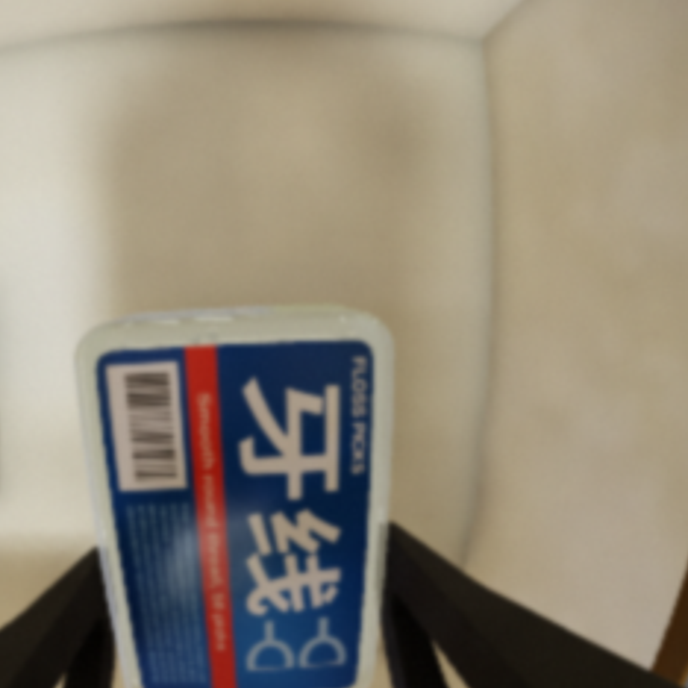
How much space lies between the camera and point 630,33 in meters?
0.11

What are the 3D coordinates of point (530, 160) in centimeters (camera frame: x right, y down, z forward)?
(6.0, -5.9, 16.6)

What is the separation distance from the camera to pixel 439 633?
75mm

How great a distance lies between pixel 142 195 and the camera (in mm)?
172

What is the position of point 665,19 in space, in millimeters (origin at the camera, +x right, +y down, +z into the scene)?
(72, -72, 96)

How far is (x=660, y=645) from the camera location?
0.10 m

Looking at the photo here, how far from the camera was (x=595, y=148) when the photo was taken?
0.432 ft

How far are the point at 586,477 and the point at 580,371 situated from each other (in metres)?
0.03

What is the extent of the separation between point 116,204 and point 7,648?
14.7cm

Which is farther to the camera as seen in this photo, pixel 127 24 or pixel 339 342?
pixel 127 24

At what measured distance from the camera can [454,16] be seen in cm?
17.0

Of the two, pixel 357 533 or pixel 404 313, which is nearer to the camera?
pixel 357 533

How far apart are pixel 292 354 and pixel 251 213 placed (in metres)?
0.10

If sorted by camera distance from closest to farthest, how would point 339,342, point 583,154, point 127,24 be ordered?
point 339,342
point 583,154
point 127,24

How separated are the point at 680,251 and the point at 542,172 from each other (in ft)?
0.21

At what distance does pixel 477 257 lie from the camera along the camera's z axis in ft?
0.65

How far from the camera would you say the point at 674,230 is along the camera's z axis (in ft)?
0.35

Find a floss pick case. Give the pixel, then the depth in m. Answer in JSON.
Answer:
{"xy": [242, 563], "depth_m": 0.096}
